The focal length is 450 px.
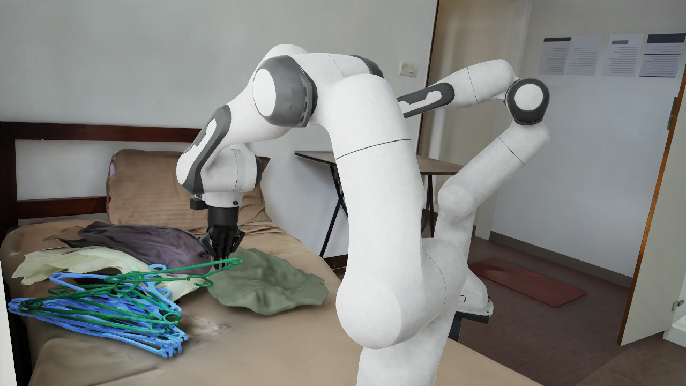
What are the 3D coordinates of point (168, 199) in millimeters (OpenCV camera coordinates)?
(-713, 25, 1831)

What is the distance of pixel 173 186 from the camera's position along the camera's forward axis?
1.86 metres

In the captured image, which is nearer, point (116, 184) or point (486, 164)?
point (486, 164)

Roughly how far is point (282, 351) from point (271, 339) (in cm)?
6.5

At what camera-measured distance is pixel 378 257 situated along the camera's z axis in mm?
543

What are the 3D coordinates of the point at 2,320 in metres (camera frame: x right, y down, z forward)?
(-0.441, 0.165, 0.580)

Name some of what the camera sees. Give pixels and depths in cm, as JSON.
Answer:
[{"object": "green plastic hanger", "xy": [233, 264], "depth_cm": 109.3}, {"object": "table", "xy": [438, 167], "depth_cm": 247.1}]

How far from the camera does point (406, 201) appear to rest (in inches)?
22.62

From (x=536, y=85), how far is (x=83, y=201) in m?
1.68

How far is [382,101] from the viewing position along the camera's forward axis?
1.932ft

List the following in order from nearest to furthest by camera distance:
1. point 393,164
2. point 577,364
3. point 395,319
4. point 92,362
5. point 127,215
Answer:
point 395,319 < point 393,164 < point 92,362 < point 127,215 < point 577,364

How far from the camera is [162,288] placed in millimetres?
1256

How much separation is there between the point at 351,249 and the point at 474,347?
5.678ft

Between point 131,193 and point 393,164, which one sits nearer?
point 393,164

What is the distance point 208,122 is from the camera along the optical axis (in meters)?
0.86

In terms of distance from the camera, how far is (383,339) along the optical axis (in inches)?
20.30

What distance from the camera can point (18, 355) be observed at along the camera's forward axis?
112.9 cm

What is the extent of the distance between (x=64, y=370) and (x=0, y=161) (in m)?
1.03
